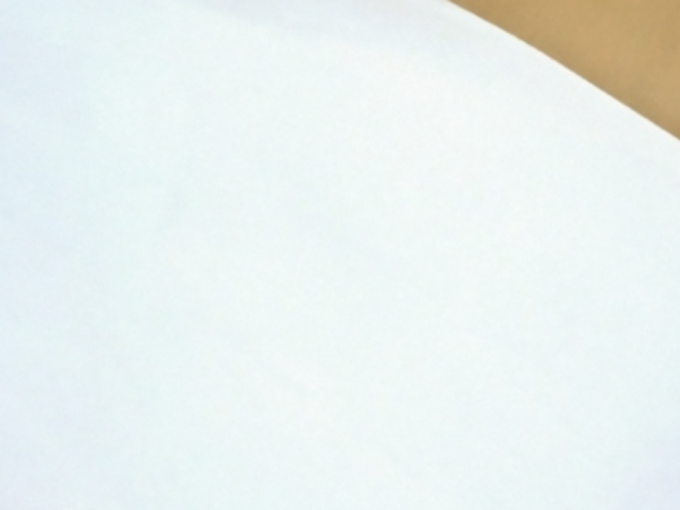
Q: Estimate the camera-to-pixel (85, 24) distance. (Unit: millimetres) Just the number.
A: 489
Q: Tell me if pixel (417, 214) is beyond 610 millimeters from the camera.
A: No
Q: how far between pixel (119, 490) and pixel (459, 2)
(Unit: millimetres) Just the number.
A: 123
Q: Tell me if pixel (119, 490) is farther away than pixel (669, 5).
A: No
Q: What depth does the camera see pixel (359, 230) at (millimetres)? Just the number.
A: 479
